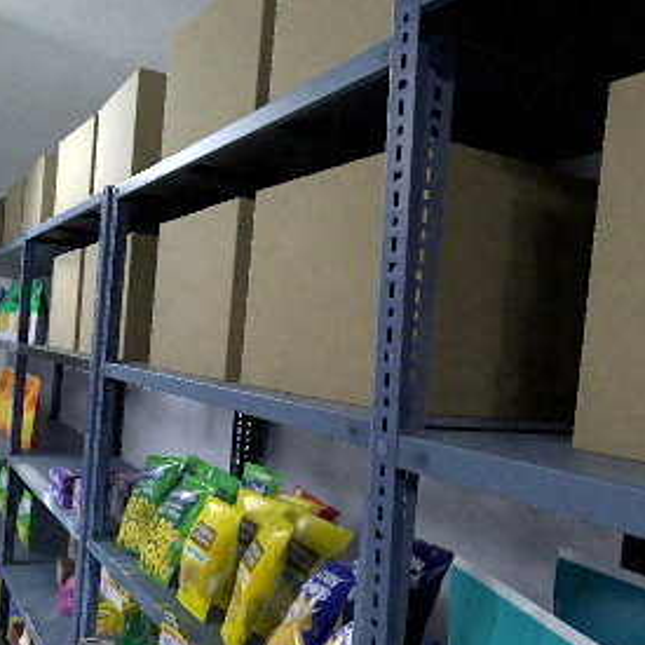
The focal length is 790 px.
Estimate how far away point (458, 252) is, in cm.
87.6
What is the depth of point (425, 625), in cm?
107.1
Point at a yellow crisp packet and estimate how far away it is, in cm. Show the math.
Location: (273, 554)
Edge pixels: (225, 642), (286, 520)
Size in the image = sqrt((286 - 225)**2 + (642 - 520)**2) = 136 px
True size ~ 20.7 cm
Depth = focal length * true size / size in the image = 790 * 20.7 / 136 = 120.2 cm
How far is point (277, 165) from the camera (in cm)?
137.3
